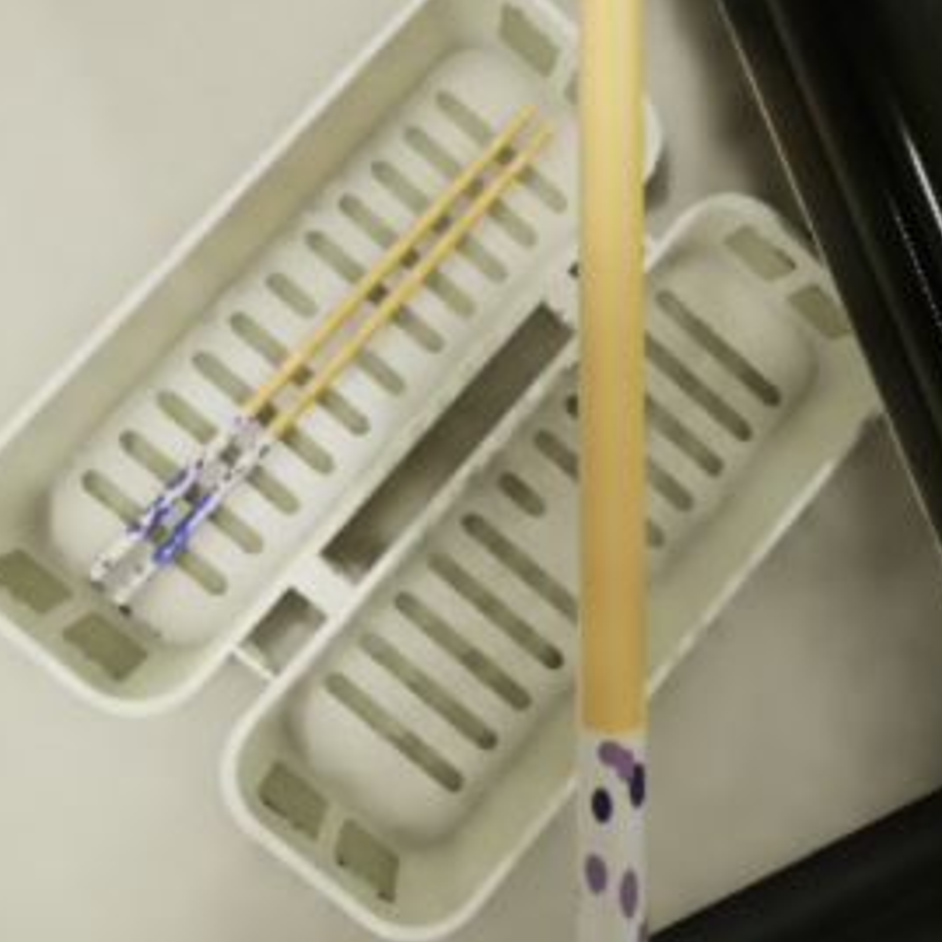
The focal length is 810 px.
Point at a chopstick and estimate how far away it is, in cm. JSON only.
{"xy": [421, 267], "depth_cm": 29.9}
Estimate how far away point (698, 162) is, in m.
0.324
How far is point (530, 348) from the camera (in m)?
0.314
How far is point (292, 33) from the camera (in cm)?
30.7
